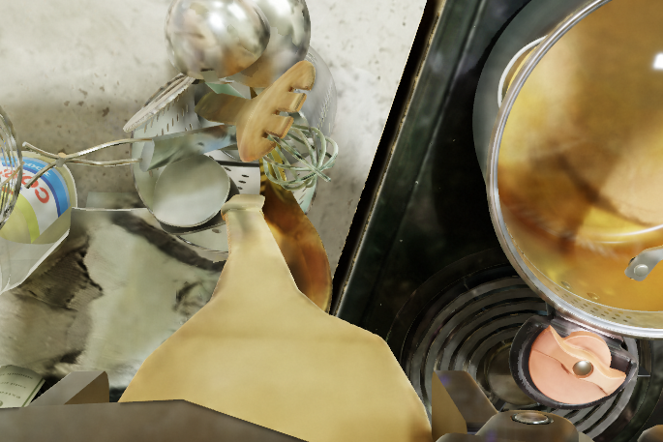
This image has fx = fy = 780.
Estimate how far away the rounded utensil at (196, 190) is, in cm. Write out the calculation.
Real span ≈ 5.3 cm
Edge pixels: (153, 204), (229, 180)
Span in the image = √((229 − 153)² + (204 − 180)²) = 80 px
Depth = focal length × real span ÷ span in the image = 780 × 5.3 ÷ 80 = 51.7 cm
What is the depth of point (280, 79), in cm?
40.6
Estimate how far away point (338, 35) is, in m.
0.625
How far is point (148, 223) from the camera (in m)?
0.649
